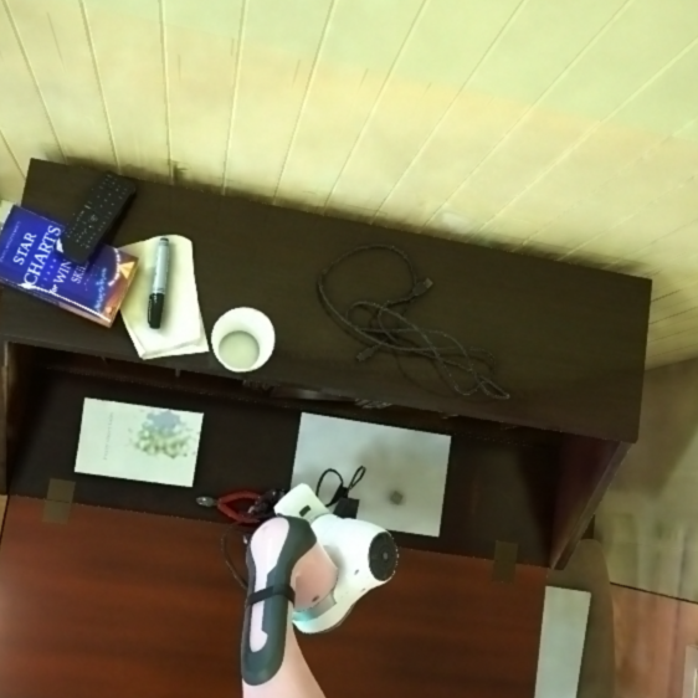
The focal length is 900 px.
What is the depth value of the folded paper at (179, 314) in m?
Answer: 1.34 meters
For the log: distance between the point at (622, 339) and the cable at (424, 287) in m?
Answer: 0.35 meters
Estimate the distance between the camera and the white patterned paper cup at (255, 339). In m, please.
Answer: 1.35 meters
